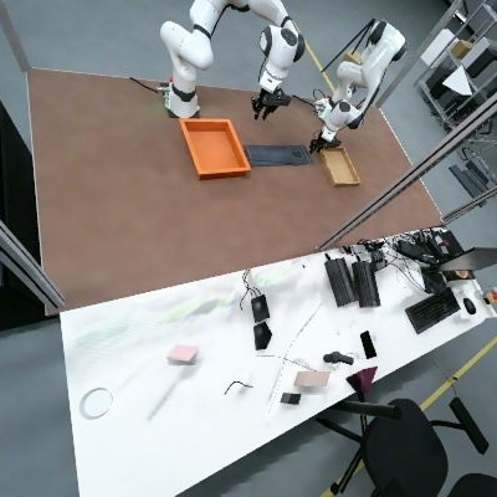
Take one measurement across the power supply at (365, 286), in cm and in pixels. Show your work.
Real size ≈ 26.2 cm
Opposite edges: (361, 261), (370, 308)
Size in pixels = √((370 − 361)² + (308 − 261)²) = 48 px
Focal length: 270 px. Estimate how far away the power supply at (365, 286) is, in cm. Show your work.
Distance = focal length × real size / size in pixels = 270 × 26.2 / 48 = 147.4 cm
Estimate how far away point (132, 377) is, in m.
0.963
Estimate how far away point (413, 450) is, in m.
1.477
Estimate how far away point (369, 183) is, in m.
1.911
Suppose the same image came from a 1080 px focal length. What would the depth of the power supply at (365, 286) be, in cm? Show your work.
Distance = focal length × real size / size in pixels = 1080 × 26.2 / 48 = 589.5 cm
